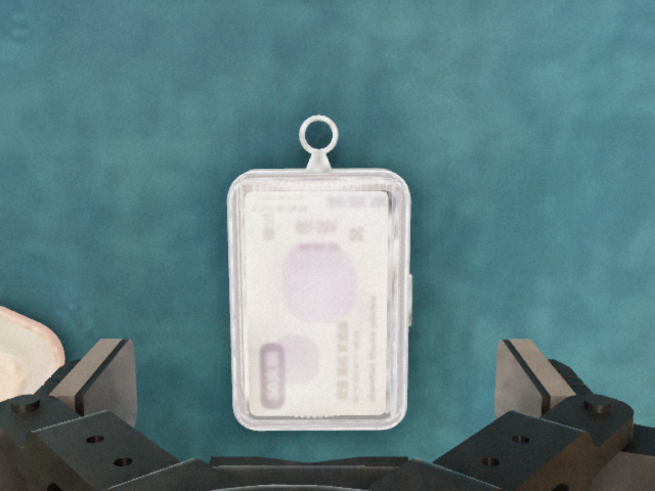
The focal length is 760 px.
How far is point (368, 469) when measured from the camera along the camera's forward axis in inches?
4.46

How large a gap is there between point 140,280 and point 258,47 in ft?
0.301

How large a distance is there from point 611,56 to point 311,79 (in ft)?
0.335

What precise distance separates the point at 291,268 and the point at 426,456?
96 millimetres

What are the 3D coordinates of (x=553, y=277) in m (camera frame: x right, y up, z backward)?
(0.081, -0.012, -0.272)

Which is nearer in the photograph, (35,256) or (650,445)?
(650,445)

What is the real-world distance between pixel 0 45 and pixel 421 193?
15.2 centimetres

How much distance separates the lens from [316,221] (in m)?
0.241

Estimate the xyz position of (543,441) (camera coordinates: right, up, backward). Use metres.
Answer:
(0.031, -0.028, -0.109)

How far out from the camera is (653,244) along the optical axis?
0.270 metres

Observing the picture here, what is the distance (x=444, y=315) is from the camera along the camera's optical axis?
27.4cm

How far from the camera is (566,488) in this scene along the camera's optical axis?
0.110 metres

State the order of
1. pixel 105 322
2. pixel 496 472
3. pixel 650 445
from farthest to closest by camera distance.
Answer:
pixel 105 322, pixel 650 445, pixel 496 472

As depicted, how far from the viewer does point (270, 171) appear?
247 millimetres

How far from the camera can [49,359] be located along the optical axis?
0.269m

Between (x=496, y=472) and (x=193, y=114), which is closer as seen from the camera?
(x=496, y=472)

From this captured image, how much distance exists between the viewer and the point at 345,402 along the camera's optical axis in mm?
253

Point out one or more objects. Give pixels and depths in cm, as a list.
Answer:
- card holder (329,303): 24.6 cm
